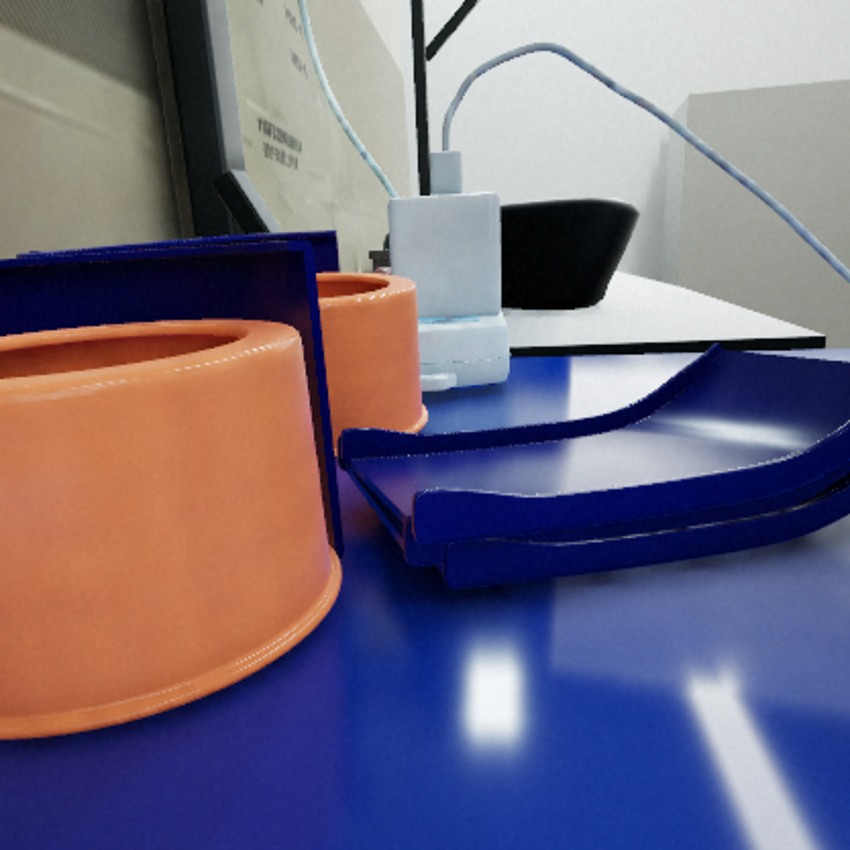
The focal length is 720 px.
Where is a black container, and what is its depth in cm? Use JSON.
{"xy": [567, 241], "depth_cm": 66.5}
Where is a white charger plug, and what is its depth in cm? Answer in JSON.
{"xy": [431, 241], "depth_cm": 31.3}
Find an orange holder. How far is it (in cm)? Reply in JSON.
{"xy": [180, 545], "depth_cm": 9.9}
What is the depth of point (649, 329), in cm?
51.7
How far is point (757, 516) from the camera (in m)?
0.14
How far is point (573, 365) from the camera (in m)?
0.37
